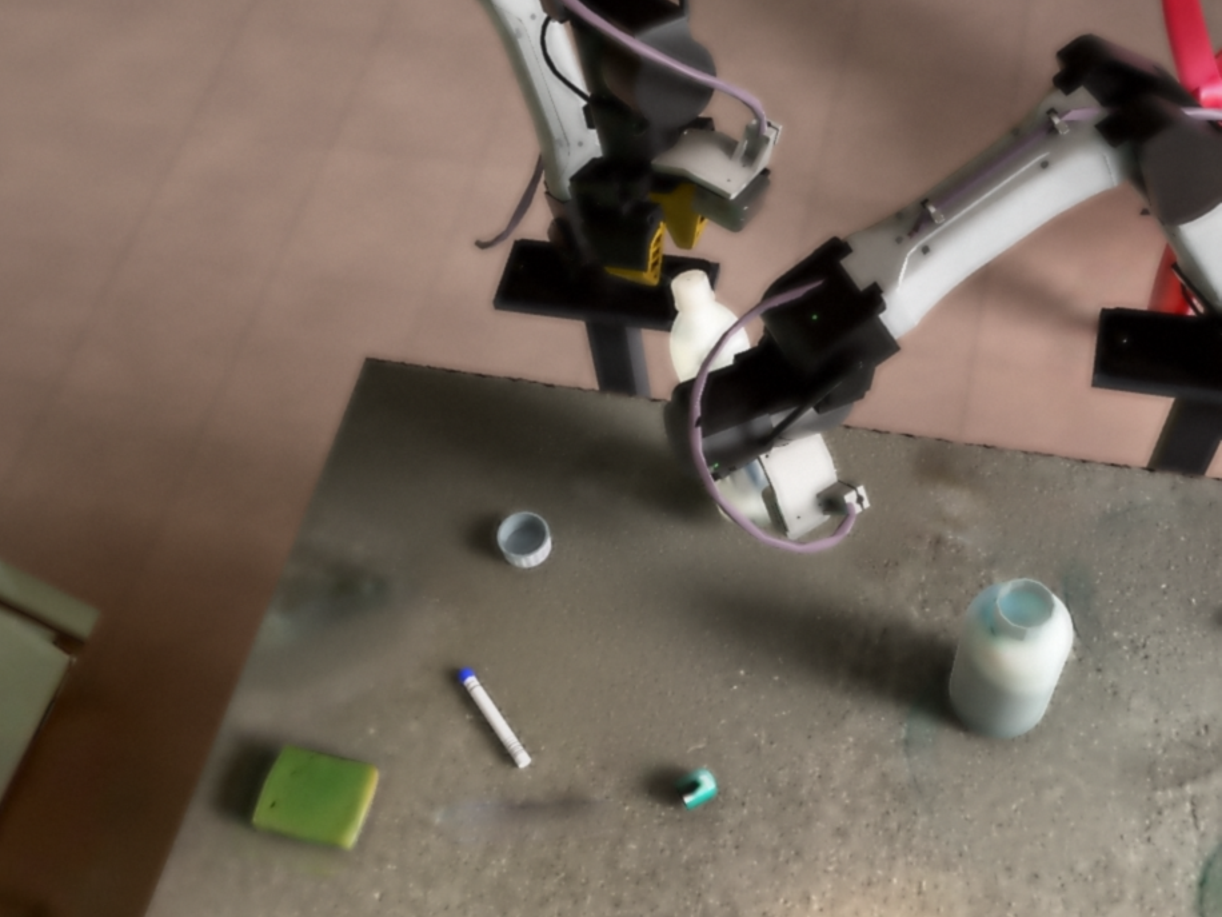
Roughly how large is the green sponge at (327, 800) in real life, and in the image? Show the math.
Real size ≈ 9.0 cm
Opposite edges: (264, 783), (368, 811)
Size in pixels = √((368 − 264)² + (811 − 783)²) = 108 px
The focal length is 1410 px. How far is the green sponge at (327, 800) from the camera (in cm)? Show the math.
Depth = focal length × real size / size in pixels = 1410 × 9.0 / 108 = 117.5 cm
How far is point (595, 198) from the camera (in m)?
1.024
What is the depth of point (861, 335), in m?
0.903
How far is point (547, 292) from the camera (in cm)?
136.9
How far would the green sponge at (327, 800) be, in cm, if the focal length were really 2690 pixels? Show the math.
Depth = focal length × real size / size in pixels = 2690 × 9.0 / 108 = 224.2 cm
